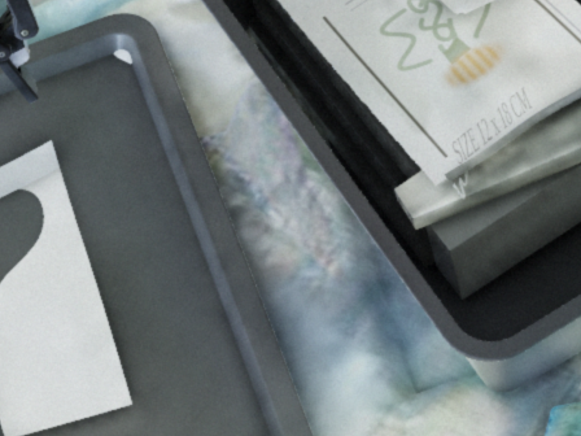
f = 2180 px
the point at x=371, y=435 camera range: 131 centimetres.
distance camera to the dark grey box at x=545, y=312: 135 centimetres.
distance camera to the thin black slabs at x=388, y=168: 135 centimetres.
the white card at x=68, y=345 observed depth: 136 centimetres.
the white printed packet at x=411, y=44 depth estimate: 135 centimetres.
range to the point at x=173, y=27: 147 centimetres.
the point at x=206, y=418 camera depth: 133 centimetres.
